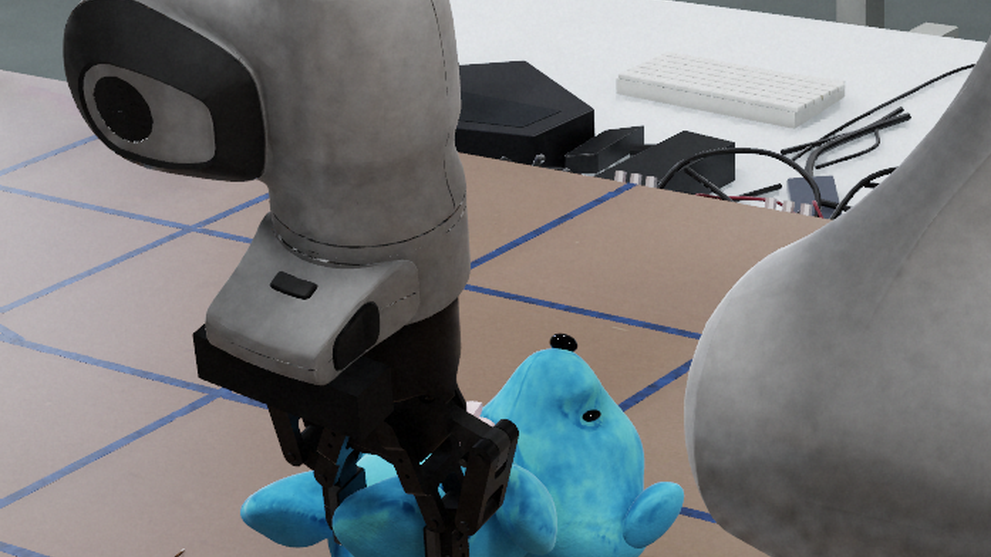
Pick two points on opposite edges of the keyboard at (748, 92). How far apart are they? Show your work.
Physical size ≈ 20.8 cm
Edges: (622, 71), (829, 106)
Size in pixels = sqrt((829 - 622)^2 + (106 - 71)^2) = 210 px
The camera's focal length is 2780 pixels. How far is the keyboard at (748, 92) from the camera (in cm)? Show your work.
Depth = focal length * physical size / size in pixels = 2780 * 20.8 / 210 = 275.4 cm
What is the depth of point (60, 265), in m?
2.063
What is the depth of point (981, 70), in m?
0.806
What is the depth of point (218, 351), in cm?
123.4
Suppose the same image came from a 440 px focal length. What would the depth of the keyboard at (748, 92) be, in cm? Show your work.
Depth = focal length * physical size / size in pixels = 440 * 20.8 / 210 = 43.6 cm
